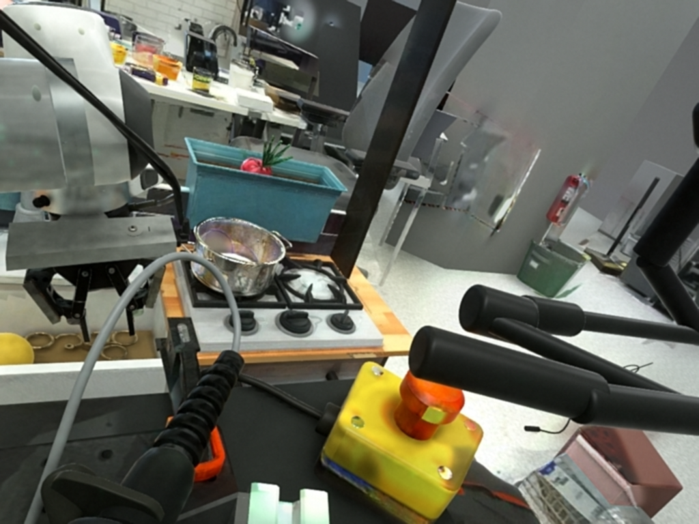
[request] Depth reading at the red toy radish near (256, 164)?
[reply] Roughly 755 mm
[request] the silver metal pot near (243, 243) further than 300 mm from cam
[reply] Yes
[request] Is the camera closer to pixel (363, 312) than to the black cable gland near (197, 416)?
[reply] No
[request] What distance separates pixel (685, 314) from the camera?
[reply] Roughly 339 mm
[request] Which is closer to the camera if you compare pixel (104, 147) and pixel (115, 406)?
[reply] Pixel (115, 406)
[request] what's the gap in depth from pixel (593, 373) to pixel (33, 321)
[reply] Roughly 413 mm
